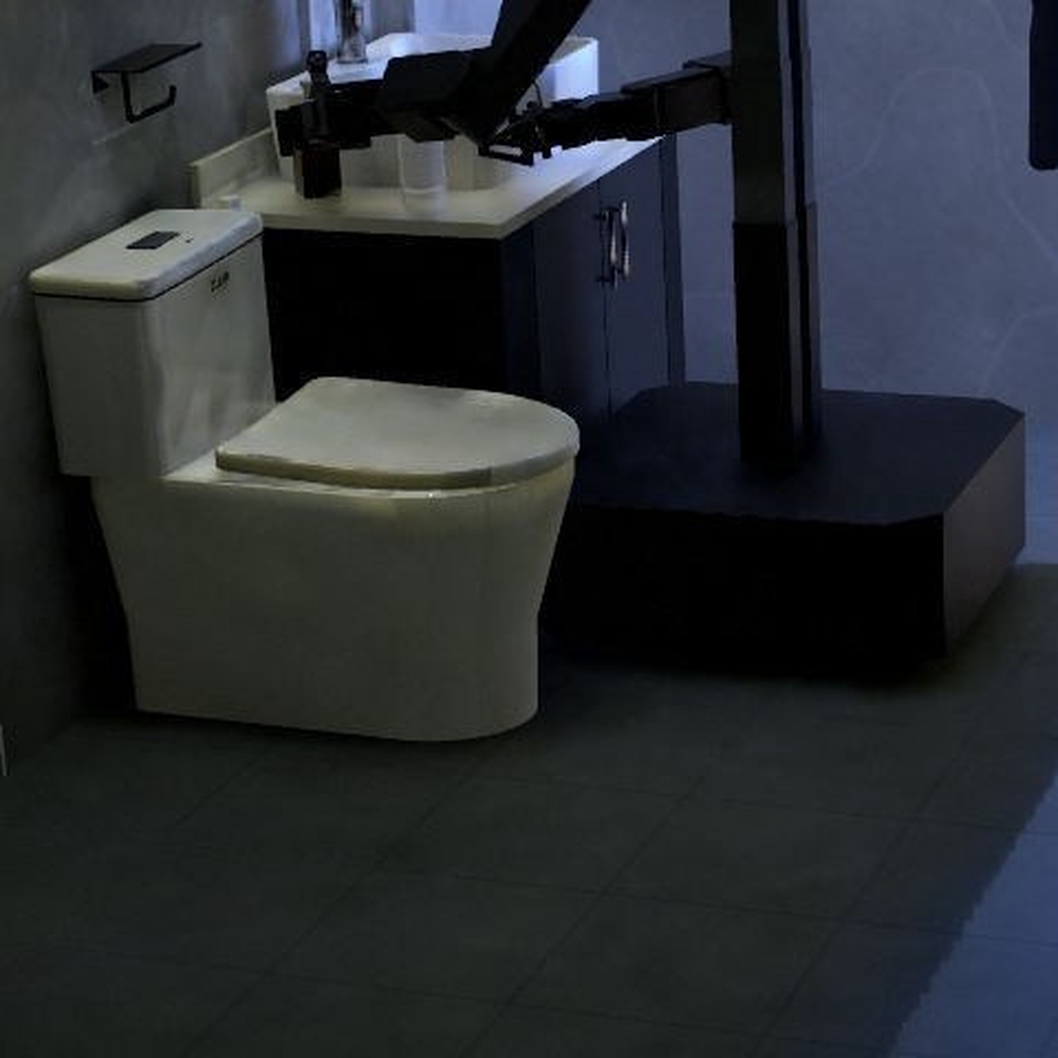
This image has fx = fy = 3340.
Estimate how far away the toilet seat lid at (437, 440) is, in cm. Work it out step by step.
Actual span ~ 44.9 cm
Edges: (253, 423), (575, 454)
Span in the image = sqrt((575 - 253)**2 + (454 - 423)**2) = 323 px
Distance from the camera = focal length * actual span / span in the image = 3340 * 44.9 / 323 = 464.3 cm
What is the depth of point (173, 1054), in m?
3.648
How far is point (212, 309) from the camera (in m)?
4.487
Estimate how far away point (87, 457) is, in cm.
442.6
